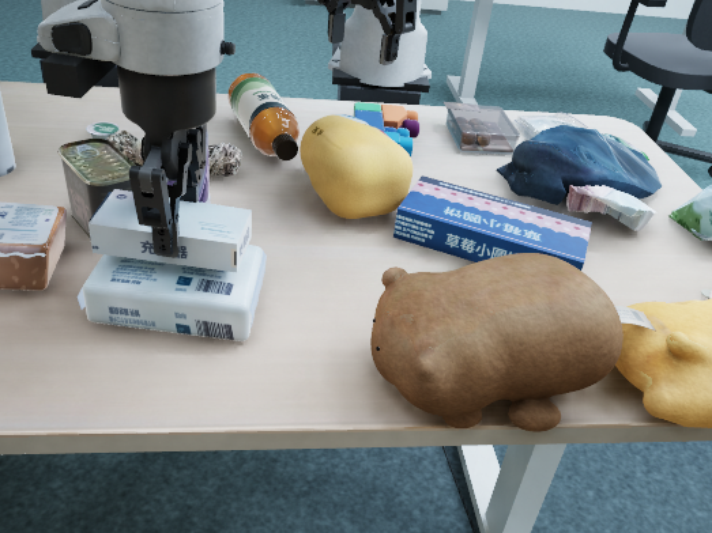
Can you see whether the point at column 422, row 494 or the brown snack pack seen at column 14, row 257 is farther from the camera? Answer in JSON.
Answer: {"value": "point at column 422, row 494"}
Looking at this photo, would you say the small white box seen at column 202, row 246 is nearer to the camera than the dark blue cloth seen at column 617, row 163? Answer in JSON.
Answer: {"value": true}
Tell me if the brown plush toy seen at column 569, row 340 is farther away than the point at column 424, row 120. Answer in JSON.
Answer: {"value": false}
